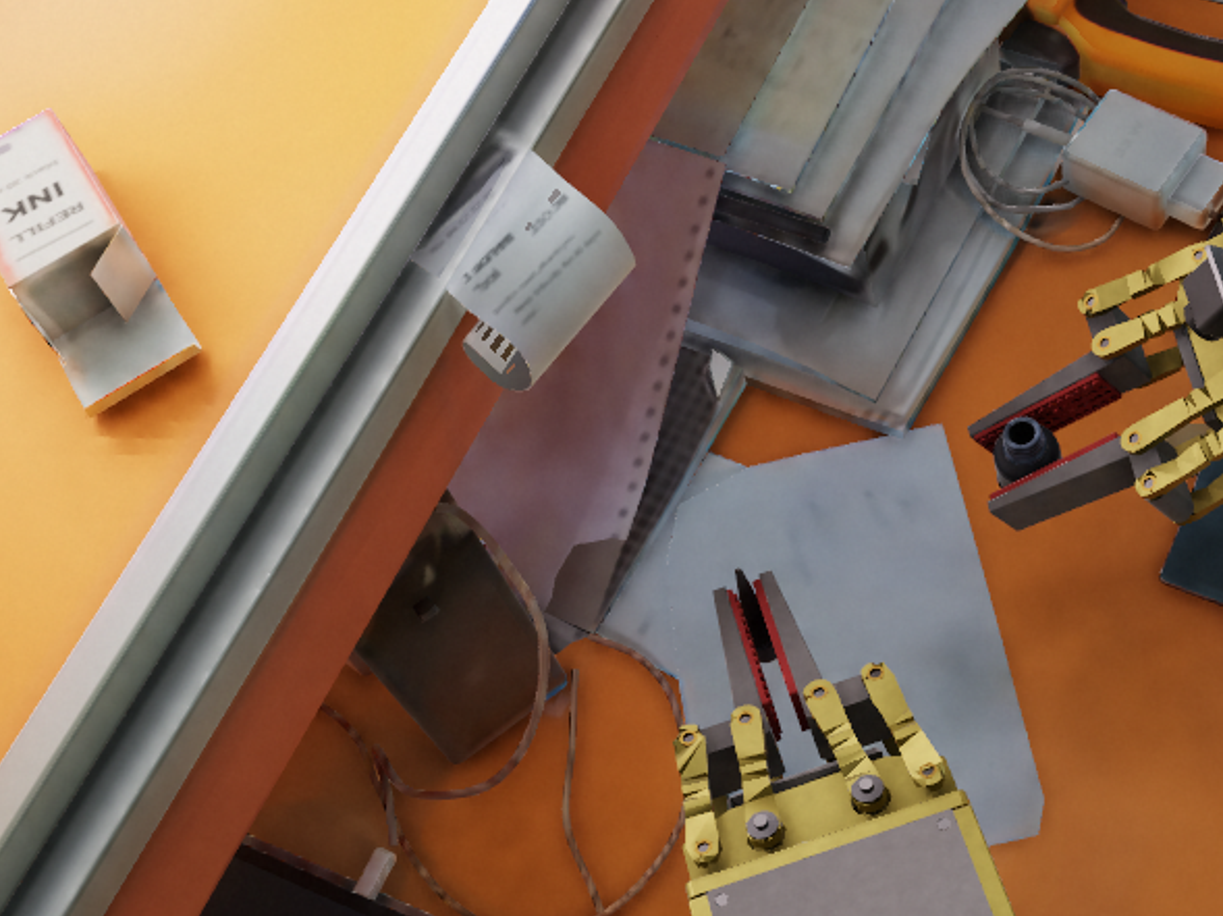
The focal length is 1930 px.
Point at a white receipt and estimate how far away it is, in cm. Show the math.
Position in the image: (538, 285)
Edge pixels: (463, 347), (589, 200)
Span in the image = sqrt((589 - 463)^2 + (347 - 200)^2) = 194 px
Actual span ≈ 6.4 cm
Distance from the camera = focal length * actual span / span in the image = 1930 * 6.4 / 194 = 63.7 cm
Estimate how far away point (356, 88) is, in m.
0.670
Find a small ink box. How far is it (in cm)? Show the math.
Position in the image: (69, 293)
Edge pixels: (12, 296), (126, 226)
Span in the image = sqrt((126 - 12)^2 + (296 - 226)^2) = 134 px
Actual span ≈ 4.2 cm
Distance from the camera = focal length * actual span / span in the image = 1930 * 4.2 / 134 = 60.5 cm
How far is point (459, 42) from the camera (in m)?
0.672
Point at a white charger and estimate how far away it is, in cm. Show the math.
Position in the image: (1105, 160)
Edge pixels: (1080, 250), (1127, 95)
Span in the image = sqrt((1127 - 1080)^2 + (250 - 95)^2) = 162 px
Actual span ≈ 8.1 cm
Distance from the camera = focal length * actual span / span in the image = 1930 * 8.1 / 162 = 96.5 cm
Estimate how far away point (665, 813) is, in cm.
86.1
